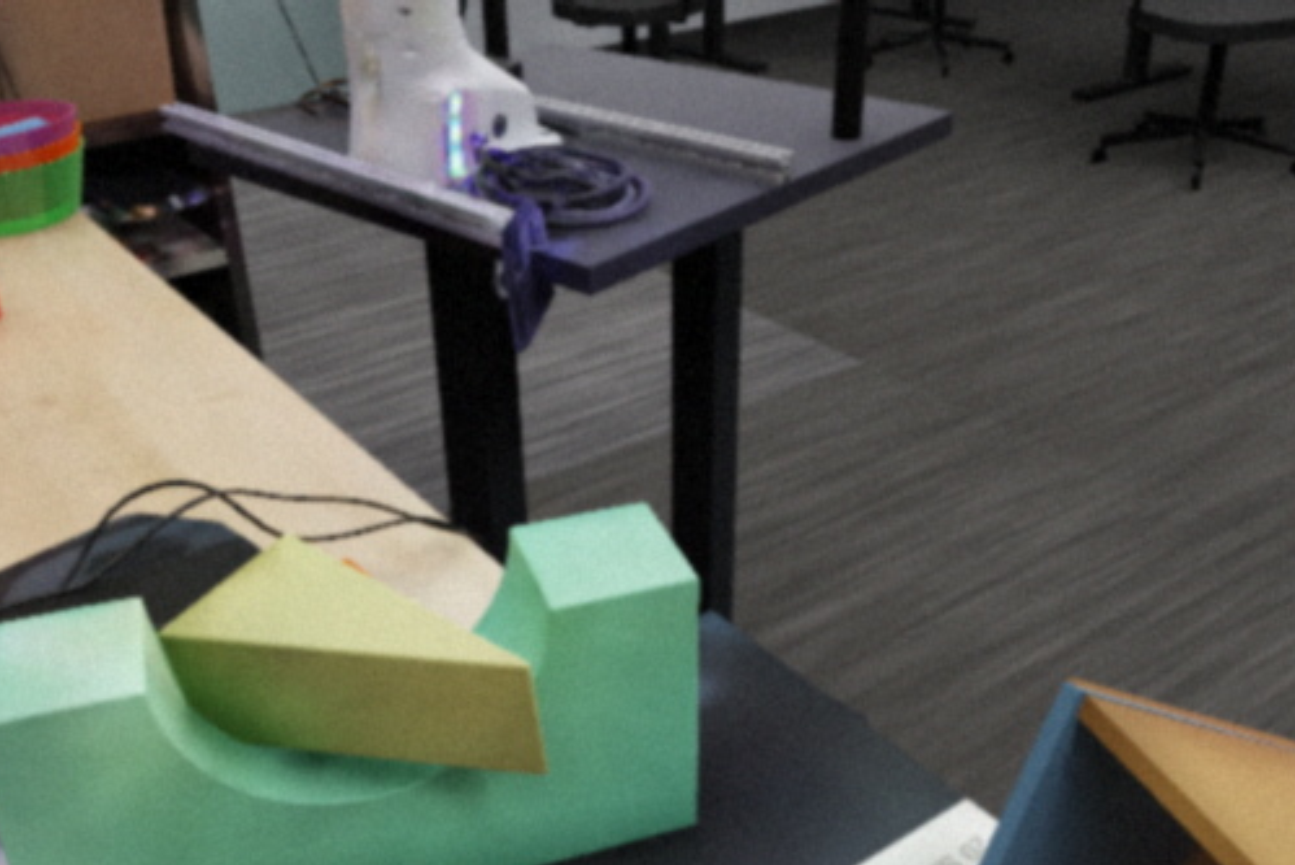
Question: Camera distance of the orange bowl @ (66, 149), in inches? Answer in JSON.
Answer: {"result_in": 35.4}

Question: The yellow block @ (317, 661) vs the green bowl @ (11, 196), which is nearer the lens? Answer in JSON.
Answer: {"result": "yellow block"}

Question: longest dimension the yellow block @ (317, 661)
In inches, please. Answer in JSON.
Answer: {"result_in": 3.0}

